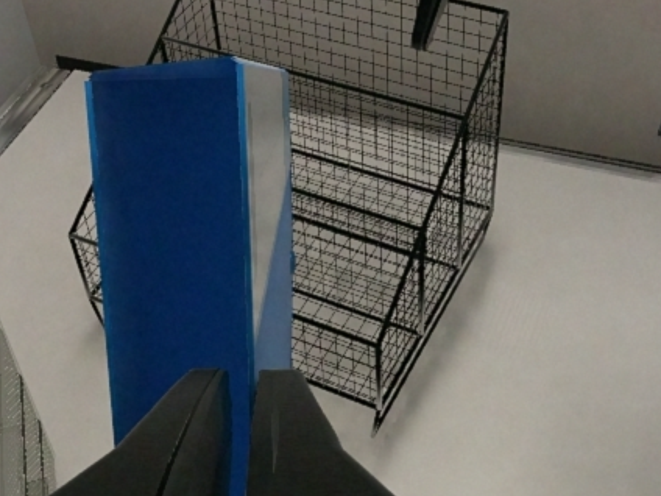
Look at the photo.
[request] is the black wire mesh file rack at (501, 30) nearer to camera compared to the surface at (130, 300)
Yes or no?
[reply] No.
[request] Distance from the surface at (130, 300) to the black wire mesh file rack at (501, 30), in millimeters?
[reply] 641
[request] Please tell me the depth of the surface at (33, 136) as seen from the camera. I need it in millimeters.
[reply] 1063
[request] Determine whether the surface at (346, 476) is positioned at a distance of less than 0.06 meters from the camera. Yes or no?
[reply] No.
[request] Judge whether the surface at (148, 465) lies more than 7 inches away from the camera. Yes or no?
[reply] No.
